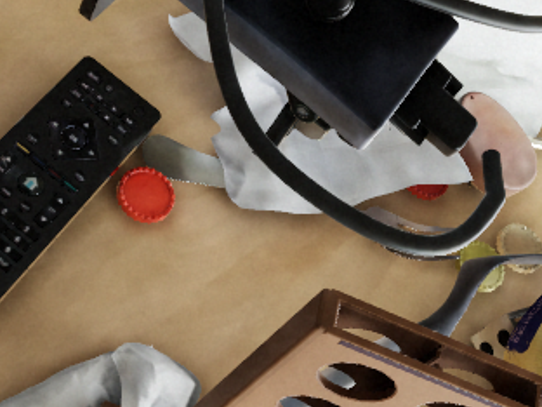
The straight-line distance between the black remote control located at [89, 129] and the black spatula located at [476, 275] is 9 in.
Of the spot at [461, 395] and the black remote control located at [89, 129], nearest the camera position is the spot at [461, 395].
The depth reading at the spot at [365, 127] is 11 in.
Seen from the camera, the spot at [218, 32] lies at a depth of 11 in.
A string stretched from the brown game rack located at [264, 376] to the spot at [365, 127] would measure 5 in.
